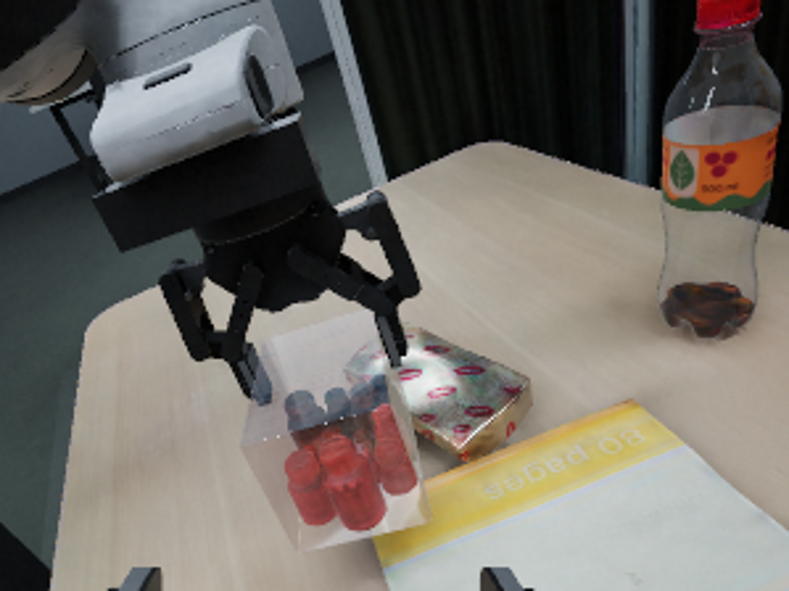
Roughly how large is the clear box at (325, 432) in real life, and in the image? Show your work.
True size: about 13.2 cm
Opposite edges: (300, 330), (353, 540)
Size in the image = sqrt((353 - 300)^2 + (540 - 330)^2) = 217 px
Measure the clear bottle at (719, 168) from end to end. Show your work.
True size: about 21.3 cm
Opposite edges: (714, 337), (724, 26)
Size in the image = sqrt((724 - 714)^2 + (337 - 26)^2) = 311 px
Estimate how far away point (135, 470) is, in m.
0.52
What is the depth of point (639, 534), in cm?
31.8
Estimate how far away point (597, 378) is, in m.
0.43
